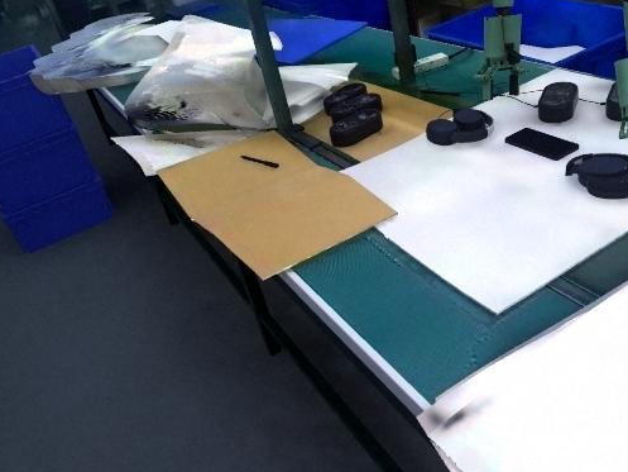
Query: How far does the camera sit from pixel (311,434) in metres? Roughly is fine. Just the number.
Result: 1.8
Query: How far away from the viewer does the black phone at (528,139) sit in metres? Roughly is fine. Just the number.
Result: 1.4
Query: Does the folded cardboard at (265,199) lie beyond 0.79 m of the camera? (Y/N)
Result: Y
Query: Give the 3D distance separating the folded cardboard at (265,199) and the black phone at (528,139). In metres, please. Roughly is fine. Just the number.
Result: 0.7
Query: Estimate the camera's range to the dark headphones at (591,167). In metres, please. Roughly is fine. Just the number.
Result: 1.2
